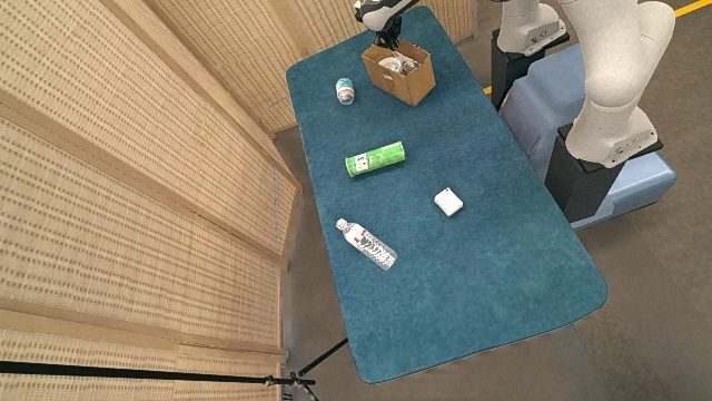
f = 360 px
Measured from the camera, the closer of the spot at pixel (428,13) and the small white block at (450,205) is the small white block at (450,205).
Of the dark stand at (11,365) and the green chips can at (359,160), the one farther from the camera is the green chips can.
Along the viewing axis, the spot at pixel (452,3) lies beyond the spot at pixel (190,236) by 29 inches.
